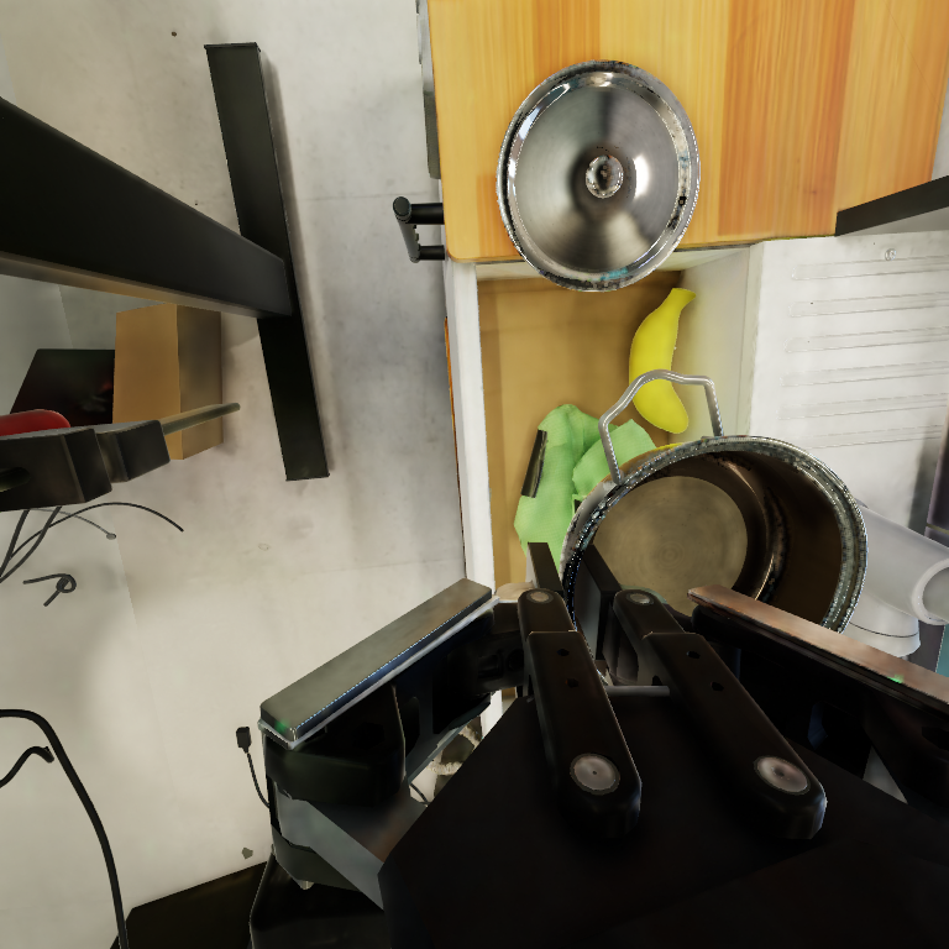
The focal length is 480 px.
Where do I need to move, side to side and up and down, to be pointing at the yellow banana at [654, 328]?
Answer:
Right 9.1 centimeters, up 8.9 centimeters.
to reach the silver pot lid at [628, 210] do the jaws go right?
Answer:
Yes.
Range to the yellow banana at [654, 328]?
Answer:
32.4 centimeters.
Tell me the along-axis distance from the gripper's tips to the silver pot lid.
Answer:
10.3 centimeters.
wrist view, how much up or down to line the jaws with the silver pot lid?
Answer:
Up 14.0 centimeters.
